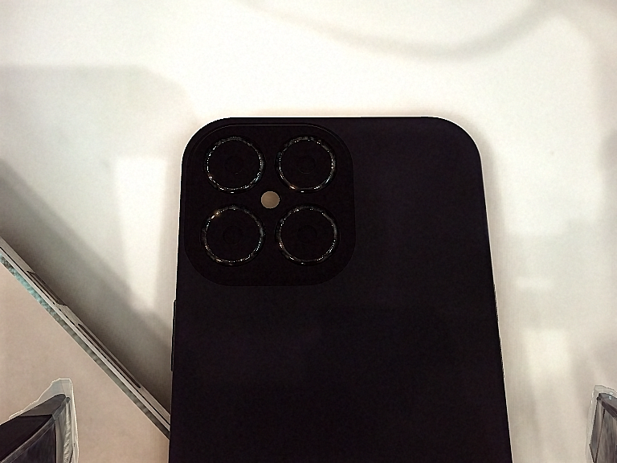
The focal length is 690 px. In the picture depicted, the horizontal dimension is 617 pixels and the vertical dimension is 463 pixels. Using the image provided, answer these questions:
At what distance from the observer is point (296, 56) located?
20.8cm

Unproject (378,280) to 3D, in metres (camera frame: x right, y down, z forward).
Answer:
(0.018, 0.012, 0.173)

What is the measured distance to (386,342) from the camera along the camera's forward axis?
16.9cm

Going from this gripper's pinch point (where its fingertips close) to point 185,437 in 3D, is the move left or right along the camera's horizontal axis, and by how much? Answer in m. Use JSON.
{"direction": "left", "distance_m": 0.032}

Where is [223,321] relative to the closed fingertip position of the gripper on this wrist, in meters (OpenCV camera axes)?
(-0.024, -0.011, 0.050)

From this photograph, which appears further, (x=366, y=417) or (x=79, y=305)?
(x=79, y=305)

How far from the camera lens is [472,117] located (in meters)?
0.198

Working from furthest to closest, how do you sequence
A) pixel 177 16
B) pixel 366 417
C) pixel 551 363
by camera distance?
pixel 177 16, pixel 551 363, pixel 366 417

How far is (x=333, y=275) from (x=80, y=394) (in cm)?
7.0

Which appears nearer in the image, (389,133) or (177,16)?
(389,133)

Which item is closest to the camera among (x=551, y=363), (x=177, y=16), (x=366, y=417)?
(x=366, y=417)

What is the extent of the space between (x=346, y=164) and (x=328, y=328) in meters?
0.043

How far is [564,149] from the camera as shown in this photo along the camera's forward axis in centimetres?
19.4

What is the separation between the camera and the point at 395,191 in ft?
0.594

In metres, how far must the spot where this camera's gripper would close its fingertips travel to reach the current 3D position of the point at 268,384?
0.048

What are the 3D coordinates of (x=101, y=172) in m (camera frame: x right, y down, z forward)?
(-0.062, -0.018, 0.208)

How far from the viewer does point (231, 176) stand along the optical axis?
0.180m

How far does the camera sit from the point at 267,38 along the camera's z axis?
0.210m

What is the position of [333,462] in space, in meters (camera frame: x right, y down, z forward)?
(0.006, 0.053, 0.160)

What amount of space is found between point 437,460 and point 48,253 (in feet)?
0.411

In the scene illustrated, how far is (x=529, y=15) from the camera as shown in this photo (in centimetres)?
20.2

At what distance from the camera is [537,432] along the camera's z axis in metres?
0.181

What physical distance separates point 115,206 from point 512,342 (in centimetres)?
12.0

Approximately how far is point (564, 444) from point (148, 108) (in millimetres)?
151

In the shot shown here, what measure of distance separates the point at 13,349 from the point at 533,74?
0.527ft
